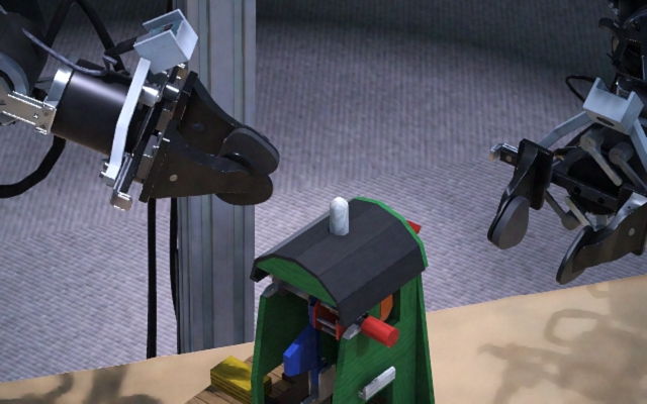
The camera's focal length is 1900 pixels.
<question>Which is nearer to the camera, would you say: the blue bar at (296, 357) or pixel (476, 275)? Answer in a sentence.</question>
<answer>Between the blue bar at (296, 357) and pixel (476, 275), the lens is nearest to the blue bar at (296, 357).</answer>
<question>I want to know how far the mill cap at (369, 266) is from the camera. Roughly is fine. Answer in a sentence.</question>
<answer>From the lens, the mill cap at (369, 266) is about 1.4 m away.</answer>
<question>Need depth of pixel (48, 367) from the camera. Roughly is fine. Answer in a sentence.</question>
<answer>Along the camera's viewing axis, pixel (48, 367) is 2.8 m out.</answer>
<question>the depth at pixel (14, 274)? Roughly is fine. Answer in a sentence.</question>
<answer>Pixel (14, 274) lies at roughly 2.9 m from the camera.</answer>
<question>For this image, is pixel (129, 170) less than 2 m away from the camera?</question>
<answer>Yes</answer>
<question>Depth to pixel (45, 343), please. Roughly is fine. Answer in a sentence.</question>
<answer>Seen from the camera, pixel (45, 343) lies at a depth of 2.8 m.</answer>
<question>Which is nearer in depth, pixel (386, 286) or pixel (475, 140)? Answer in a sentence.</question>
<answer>Of the two, pixel (386, 286) and pixel (475, 140), the one nearest the camera is pixel (386, 286).</answer>
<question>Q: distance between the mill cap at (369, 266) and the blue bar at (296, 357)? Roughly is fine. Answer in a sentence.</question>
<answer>The straight-line distance between the mill cap at (369, 266) and the blue bar at (296, 357) is 0.1 m.</answer>
